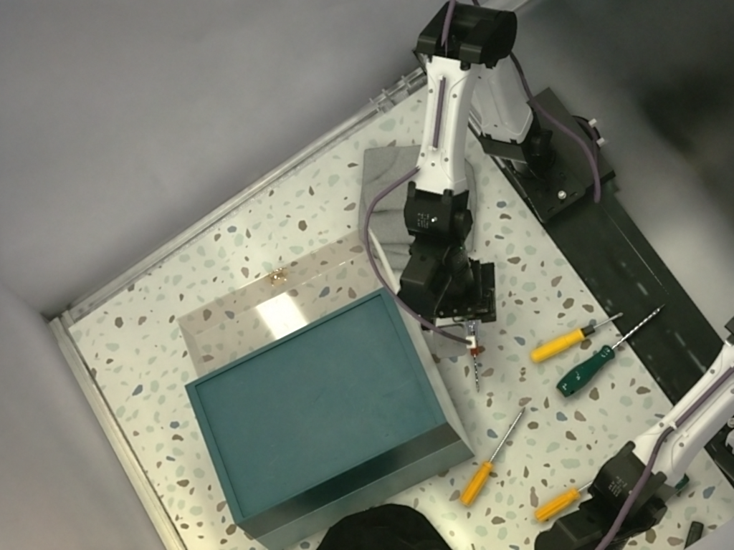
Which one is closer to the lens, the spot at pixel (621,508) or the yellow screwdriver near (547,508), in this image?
The spot at pixel (621,508).

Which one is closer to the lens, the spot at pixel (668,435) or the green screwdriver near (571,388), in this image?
The spot at pixel (668,435).

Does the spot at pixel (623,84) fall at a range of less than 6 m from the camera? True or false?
True.

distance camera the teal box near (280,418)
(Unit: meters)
2.64 m.

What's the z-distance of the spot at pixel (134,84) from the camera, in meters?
2.72 m.

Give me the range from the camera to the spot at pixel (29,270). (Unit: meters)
2.93 m.

